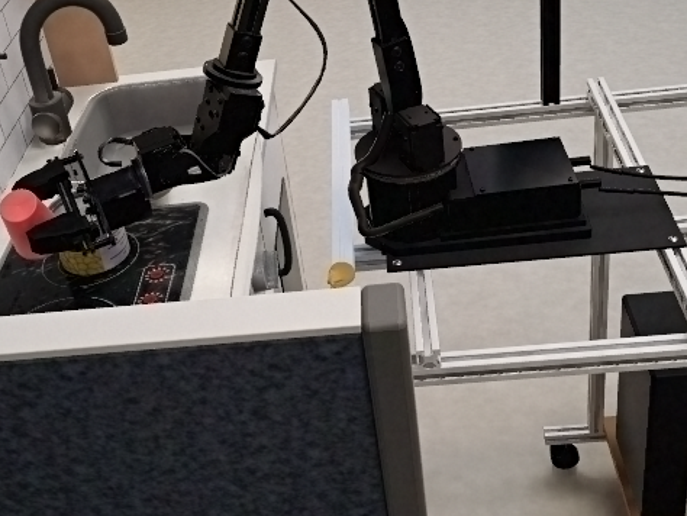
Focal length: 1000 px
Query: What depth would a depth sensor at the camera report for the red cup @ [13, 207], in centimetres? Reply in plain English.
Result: Close to 78.7 cm.
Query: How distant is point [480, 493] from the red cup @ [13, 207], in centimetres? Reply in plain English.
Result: The distance is about 95.9 cm.
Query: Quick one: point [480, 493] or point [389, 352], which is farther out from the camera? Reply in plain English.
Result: I think point [480, 493].
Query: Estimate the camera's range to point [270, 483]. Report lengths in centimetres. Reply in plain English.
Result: The camera is 45.9 cm from point [270, 483].
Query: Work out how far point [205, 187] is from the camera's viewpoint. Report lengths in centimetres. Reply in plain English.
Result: It's 101.2 cm away.
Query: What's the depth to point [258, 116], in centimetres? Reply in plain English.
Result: Approximately 80.9 cm.
